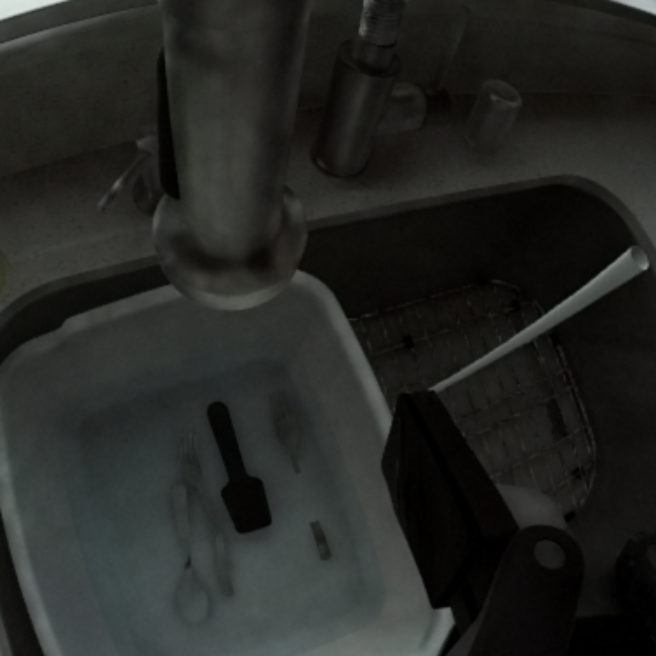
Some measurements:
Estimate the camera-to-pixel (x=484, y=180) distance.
Around 17.0 in

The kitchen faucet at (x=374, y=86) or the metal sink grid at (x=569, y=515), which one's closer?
The kitchen faucet

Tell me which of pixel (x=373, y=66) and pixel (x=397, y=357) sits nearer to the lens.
Pixel (x=373, y=66)

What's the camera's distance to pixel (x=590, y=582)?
Around 2.1 in

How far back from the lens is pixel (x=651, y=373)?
Around 19.9 in

